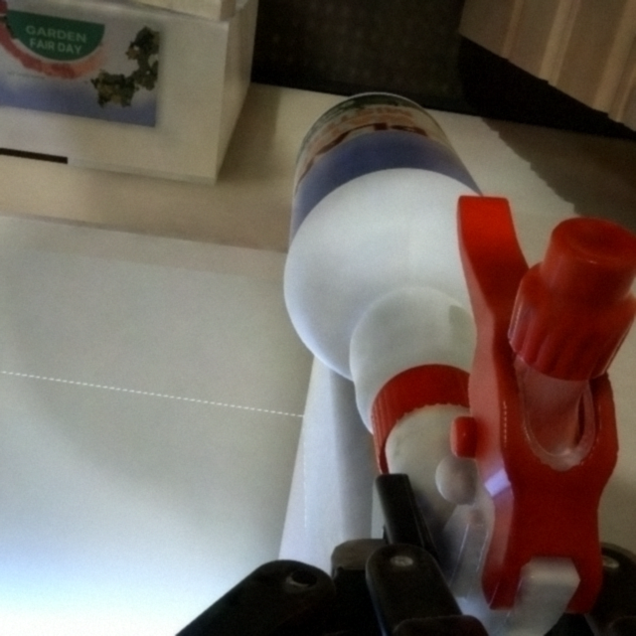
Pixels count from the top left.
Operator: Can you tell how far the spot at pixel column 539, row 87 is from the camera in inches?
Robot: 45.2 inches
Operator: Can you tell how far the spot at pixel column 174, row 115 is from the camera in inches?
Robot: 22.4 inches
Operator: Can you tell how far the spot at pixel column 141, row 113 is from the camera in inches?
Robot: 22.3 inches
